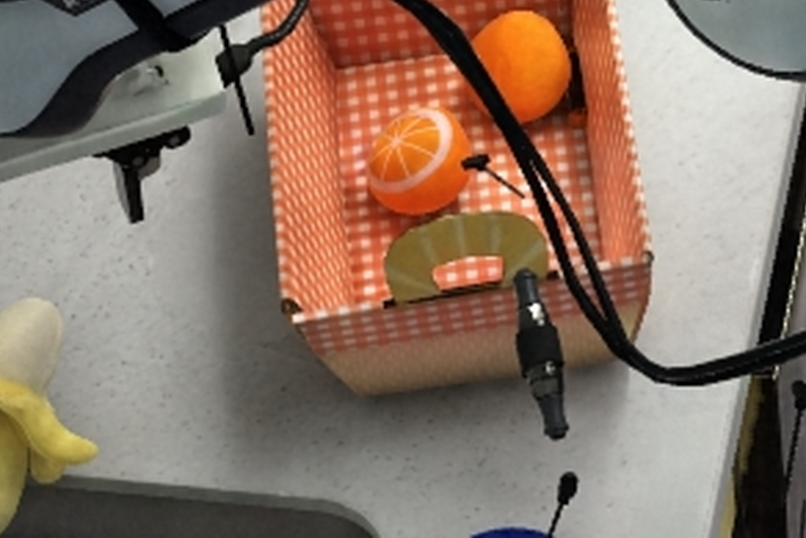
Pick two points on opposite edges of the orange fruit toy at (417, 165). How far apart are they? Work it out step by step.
Physical span ~ 5.6 cm
Opposite edges: (381, 202), (459, 124)
Span in the image = sqrt((459 - 381)**2 + (202 - 124)**2) = 110 px
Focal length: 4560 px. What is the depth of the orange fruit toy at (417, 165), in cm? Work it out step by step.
Distance from the camera = focal length * physical span / span in the image = 4560 * 5.6 / 110 = 232.1 cm
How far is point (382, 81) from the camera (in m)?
2.391
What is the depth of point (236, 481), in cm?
222.4
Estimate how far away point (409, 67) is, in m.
2.396
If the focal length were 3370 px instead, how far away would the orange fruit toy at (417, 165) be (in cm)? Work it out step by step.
Distance from the camera = focal length * physical span / span in the image = 3370 * 5.6 / 110 = 171.6 cm
